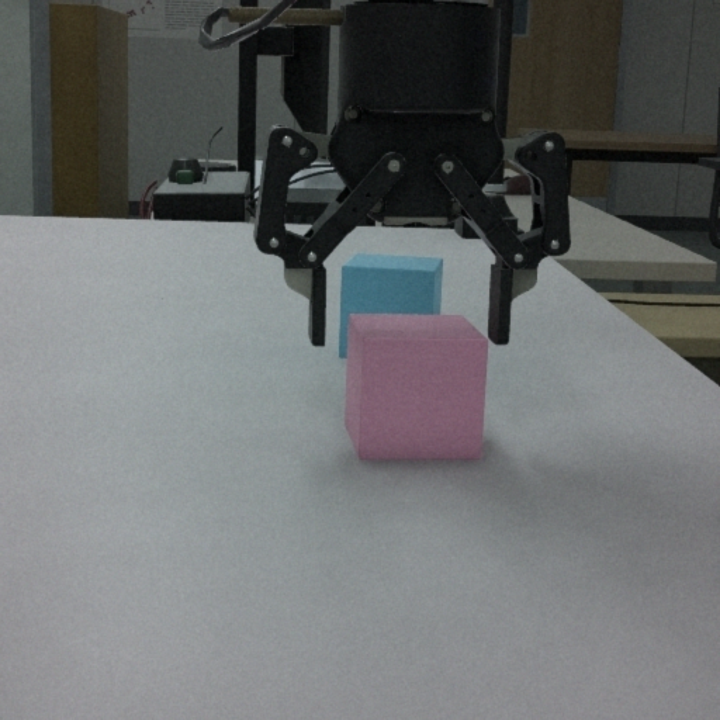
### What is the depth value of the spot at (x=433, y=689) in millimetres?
395 millimeters

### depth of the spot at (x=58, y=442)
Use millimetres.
632 millimeters

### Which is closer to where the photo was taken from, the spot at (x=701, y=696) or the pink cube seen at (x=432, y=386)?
the spot at (x=701, y=696)

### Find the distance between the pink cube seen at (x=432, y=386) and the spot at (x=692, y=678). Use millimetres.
235 millimeters

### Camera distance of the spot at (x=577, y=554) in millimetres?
510 millimeters

